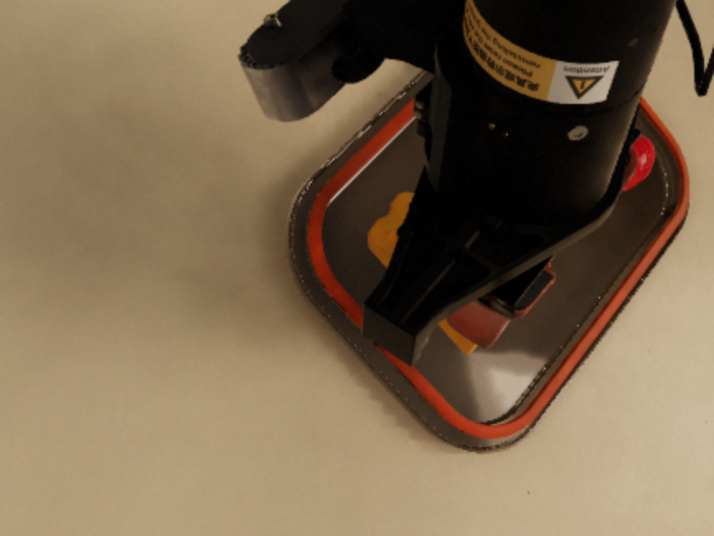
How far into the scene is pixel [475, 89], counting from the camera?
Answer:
~11.2 in
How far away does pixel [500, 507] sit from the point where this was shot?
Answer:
~17.3 in
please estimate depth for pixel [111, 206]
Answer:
~15.4 in
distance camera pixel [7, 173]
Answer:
~14.9 in
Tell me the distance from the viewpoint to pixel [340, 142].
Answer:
~17.4 in
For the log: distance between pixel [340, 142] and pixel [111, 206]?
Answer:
~4.3 in
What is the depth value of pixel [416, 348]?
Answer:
~11.7 in
